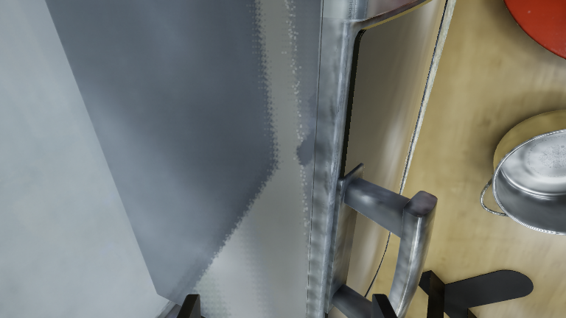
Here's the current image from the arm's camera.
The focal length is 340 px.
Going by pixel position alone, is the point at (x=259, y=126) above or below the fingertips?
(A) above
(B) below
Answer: A
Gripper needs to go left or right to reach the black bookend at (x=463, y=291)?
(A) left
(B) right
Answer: B
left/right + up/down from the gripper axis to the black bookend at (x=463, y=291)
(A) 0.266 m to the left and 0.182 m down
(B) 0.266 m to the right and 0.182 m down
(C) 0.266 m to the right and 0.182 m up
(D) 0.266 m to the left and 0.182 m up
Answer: B
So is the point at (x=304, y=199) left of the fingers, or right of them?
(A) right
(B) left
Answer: A
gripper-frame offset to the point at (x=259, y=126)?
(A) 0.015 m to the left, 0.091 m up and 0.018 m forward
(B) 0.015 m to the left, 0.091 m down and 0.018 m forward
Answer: A
